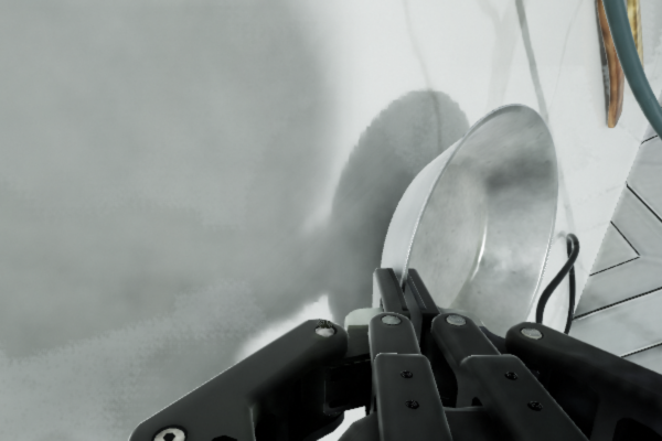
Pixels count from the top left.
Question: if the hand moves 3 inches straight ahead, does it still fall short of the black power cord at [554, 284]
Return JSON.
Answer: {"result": true}

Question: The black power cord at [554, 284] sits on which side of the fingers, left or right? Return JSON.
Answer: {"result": "right"}

